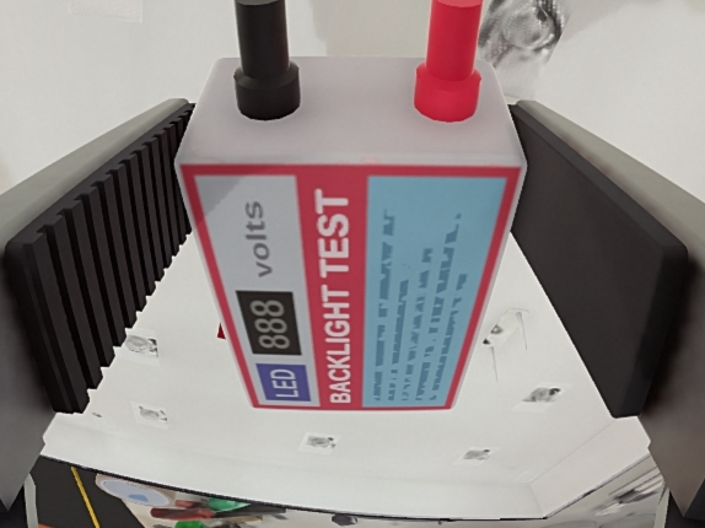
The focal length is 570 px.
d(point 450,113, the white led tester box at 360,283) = 3.7 centimetres.
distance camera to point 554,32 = 15.7 centimetres.
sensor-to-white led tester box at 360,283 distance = 10.7 centimetres.
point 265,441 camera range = 42.2 centimetres.
